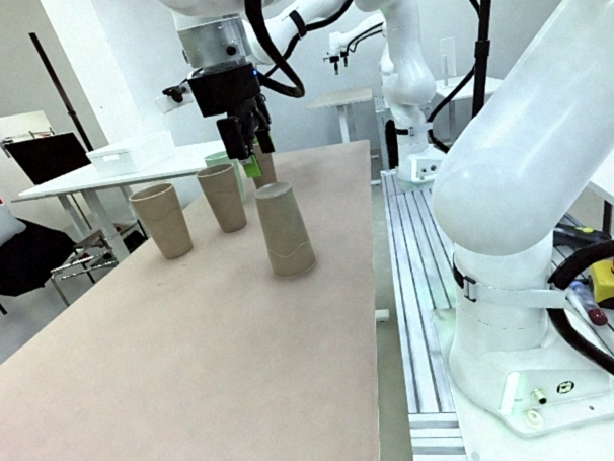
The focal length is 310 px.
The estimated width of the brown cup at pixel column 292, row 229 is 7.5 centimetres.
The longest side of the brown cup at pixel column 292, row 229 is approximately 17.6 centimetres.
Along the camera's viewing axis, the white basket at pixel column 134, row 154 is 150.6 centimetres out.
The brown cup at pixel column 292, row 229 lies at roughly 53.5 centimetres from the camera.
